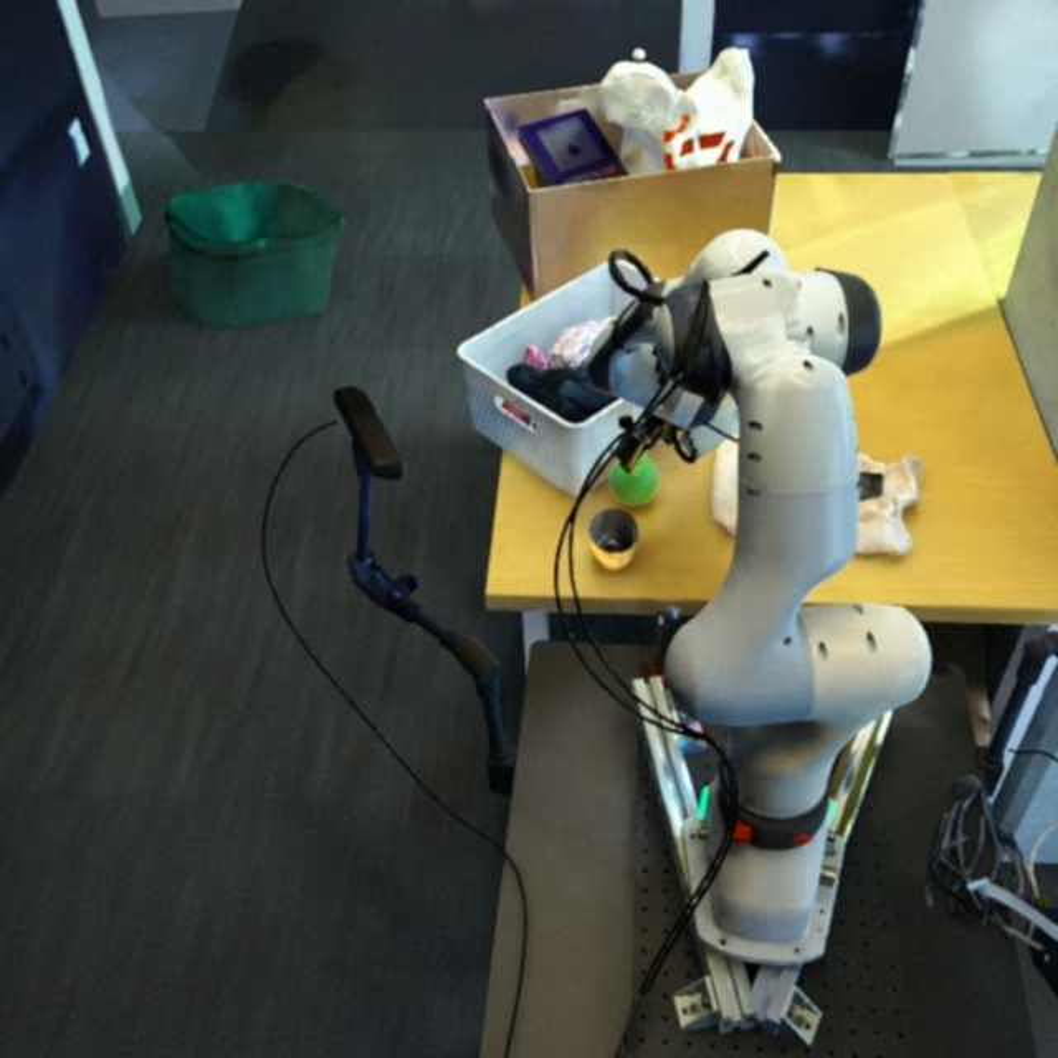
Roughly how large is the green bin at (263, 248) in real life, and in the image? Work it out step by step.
True size ≈ 43.9 cm
Edges: (250, 182), (264, 322)
Size in the image = √((264 - 250)² + (322 - 182)²) = 141 px
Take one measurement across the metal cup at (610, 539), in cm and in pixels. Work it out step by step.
True size ≈ 7.3 cm
Edges: (590, 539), (637, 539)
Size in the image = 637 - 590 = 47 px
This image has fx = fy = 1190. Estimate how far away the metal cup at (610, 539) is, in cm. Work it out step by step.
Depth = focal length · true size / size in the image = 1190 · 7.3 / 47 = 184.8 cm
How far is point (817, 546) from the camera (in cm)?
107.2
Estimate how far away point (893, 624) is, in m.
1.13
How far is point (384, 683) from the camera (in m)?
2.58
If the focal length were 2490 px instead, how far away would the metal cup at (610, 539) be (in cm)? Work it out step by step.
Depth = focal length · true size / size in the image = 2490 · 7.3 / 47 = 386.7 cm
